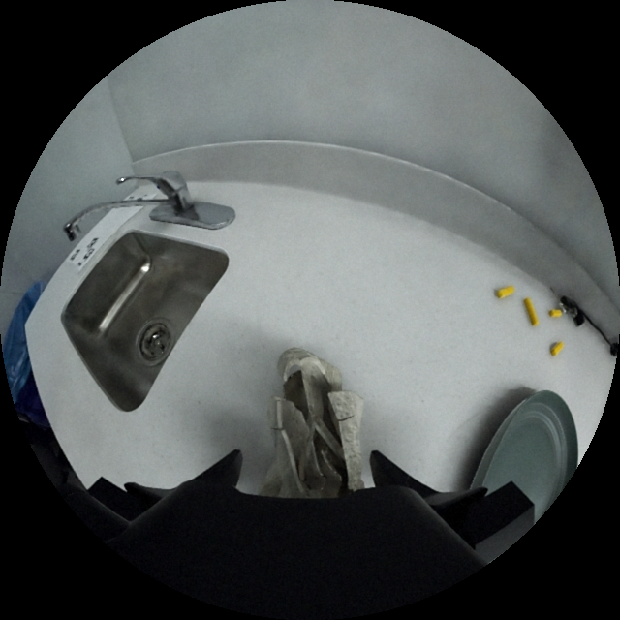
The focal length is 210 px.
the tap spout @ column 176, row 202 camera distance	303 millimetres
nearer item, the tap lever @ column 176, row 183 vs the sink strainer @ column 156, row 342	the tap lever
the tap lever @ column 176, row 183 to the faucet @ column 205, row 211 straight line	78 millimetres
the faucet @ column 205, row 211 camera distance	322 millimetres
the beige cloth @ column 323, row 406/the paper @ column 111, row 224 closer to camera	the beige cloth
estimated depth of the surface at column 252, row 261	275 millimetres
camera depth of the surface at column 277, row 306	237 millimetres
